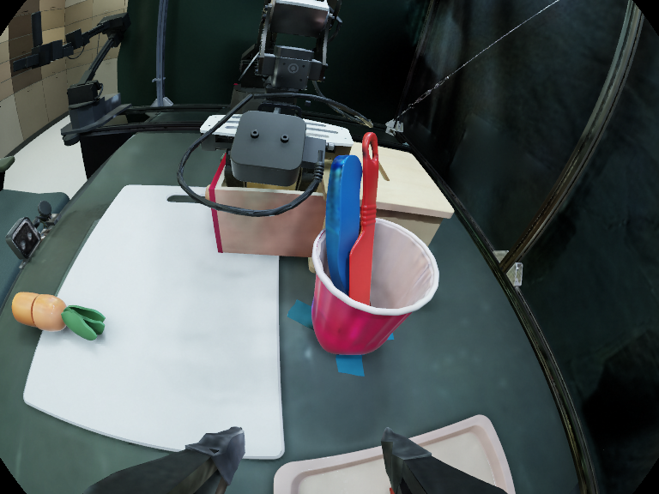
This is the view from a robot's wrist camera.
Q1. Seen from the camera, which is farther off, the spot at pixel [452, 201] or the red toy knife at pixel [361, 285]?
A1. spot at pixel [452, 201]

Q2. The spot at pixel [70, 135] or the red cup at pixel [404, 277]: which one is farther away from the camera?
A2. spot at pixel [70, 135]

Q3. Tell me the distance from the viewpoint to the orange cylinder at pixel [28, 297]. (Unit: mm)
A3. 148

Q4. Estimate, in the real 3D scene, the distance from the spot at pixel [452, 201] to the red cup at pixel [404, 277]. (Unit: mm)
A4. 350

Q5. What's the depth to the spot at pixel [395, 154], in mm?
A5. 358

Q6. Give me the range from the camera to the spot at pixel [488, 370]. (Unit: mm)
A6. 260

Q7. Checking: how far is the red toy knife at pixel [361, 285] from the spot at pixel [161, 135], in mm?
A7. 594

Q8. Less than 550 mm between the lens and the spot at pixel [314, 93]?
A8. no

